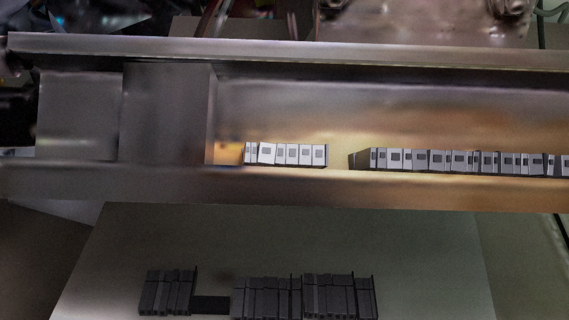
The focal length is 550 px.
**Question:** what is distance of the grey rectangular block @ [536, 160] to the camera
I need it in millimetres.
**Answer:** 144 mm.

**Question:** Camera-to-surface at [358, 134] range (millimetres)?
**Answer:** 168 mm.

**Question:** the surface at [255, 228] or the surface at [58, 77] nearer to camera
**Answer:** The surface at [58, 77].

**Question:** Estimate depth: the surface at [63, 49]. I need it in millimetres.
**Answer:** 147 mm.

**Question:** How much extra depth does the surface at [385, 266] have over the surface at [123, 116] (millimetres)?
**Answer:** 139 mm.

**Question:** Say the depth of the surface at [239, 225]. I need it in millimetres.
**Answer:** 303 mm.

